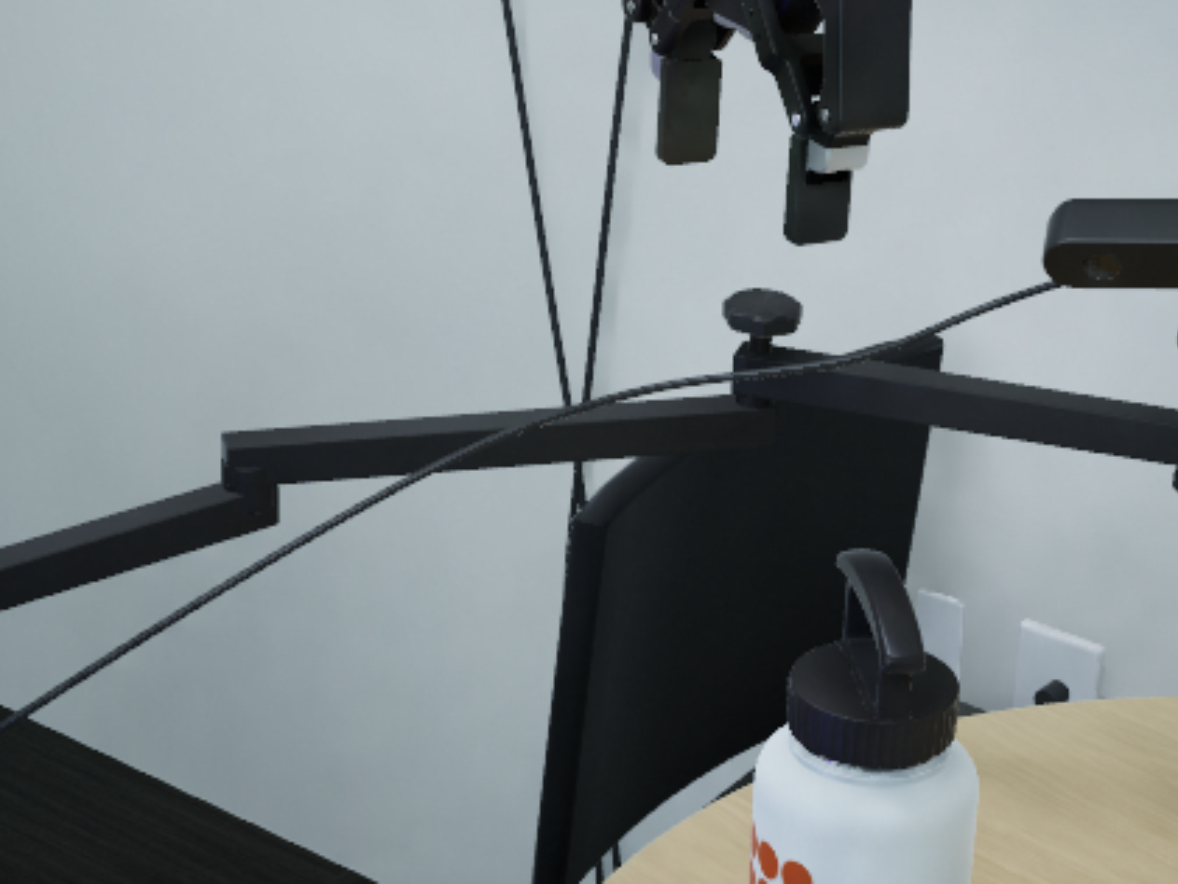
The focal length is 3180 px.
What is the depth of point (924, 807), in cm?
125.6
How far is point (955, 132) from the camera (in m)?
2.217
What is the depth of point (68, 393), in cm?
288.3
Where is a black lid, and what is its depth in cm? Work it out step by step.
Pixel: (880, 661)
Edges: (866, 766), (889, 557)
Size in pixels = sqrt((889 - 866)^2 + (766 - 557)^2) = 210 px
True size: about 8.4 cm
Depth = focal length * true size / size in pixels = 3180 * 8.4 / 210 = 127.2 cm
